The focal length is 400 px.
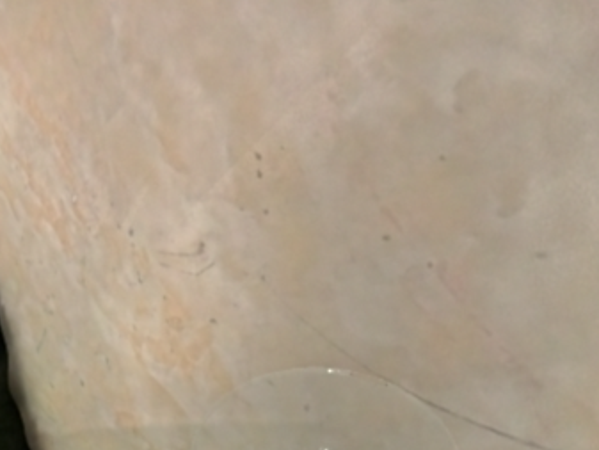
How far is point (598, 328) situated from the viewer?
0.095 metres

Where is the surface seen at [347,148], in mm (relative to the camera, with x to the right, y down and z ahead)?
(14, -20, 122)

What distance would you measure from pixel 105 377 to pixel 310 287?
14.3 centimetres

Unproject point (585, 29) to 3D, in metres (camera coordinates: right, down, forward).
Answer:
(0.061, -0.040, 0.091)

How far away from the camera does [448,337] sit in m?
0.113

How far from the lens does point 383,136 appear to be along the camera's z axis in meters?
0.116

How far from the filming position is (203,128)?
148 mm

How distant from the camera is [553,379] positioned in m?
0.101

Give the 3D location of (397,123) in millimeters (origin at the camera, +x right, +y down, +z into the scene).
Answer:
(27, -25, 114)

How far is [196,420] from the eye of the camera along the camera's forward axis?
17.5cm

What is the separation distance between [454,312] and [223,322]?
89mm

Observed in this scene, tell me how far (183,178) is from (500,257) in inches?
4.41

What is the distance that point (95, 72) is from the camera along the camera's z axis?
0.565 feet

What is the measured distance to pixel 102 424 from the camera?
0.217m

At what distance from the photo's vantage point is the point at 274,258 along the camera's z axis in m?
0.140

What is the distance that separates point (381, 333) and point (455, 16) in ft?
0.286
